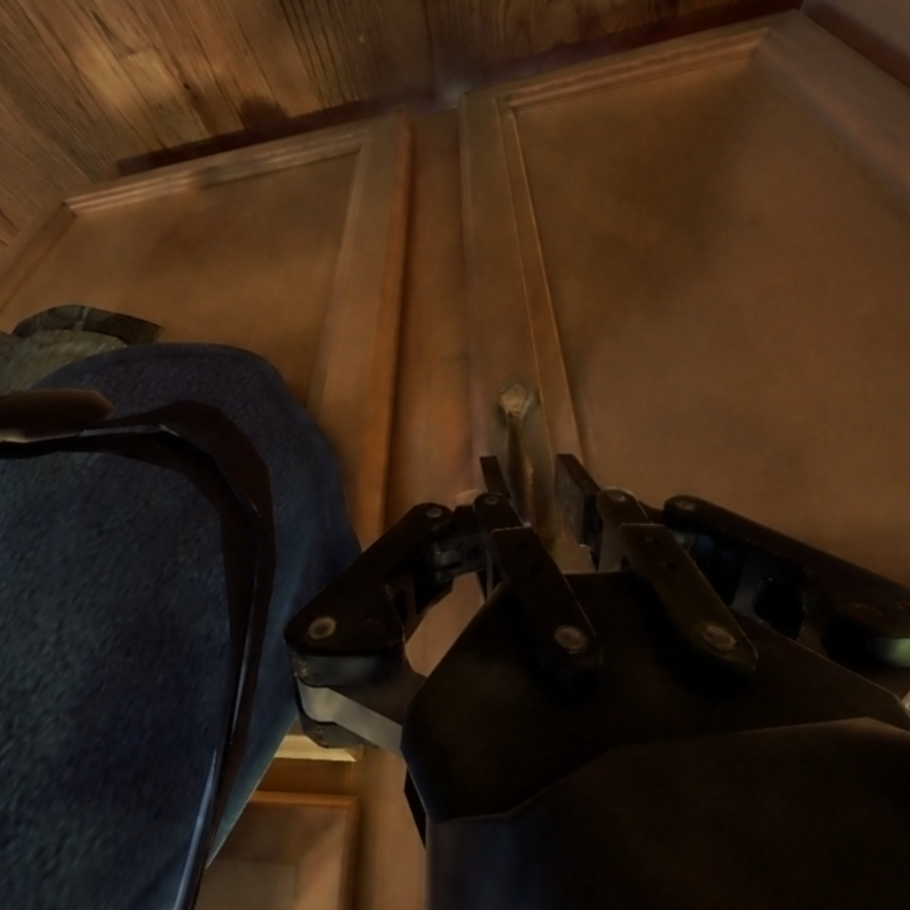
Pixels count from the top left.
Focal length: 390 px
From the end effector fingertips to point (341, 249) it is 260 millimetres.
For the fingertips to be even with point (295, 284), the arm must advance 191 millimetres.
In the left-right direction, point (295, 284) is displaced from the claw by 157 millimetres left.
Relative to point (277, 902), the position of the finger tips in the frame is higher.
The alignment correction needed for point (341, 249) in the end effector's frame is 119 millimetres left and 112 millimetres up.
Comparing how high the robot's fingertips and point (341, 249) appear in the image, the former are lower.
